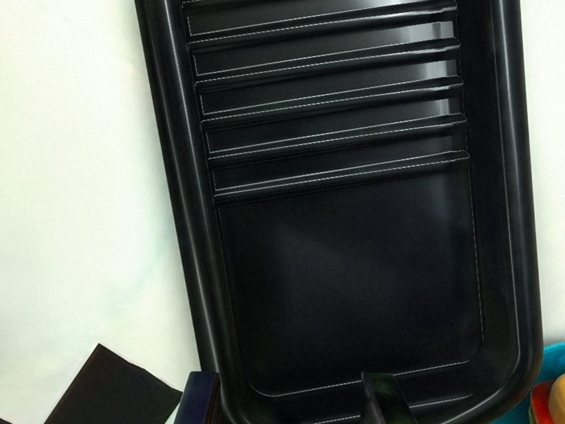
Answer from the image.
1. Less than 50cm between the lens and pixel (185, 236)?
A. No
B. Yes
B
2. What's the distance to pixel (390, 364) from the camera position?
A. 63.6cm
B. 100.2cm
C. 25.6cm
D. 40.4cm
C
3. What distance is there between pixel (93, 130) and pixel (511, 25)?
A. 18.3cm
B. 11.0cm
C. 30.6cm
D. 51.1cm
A
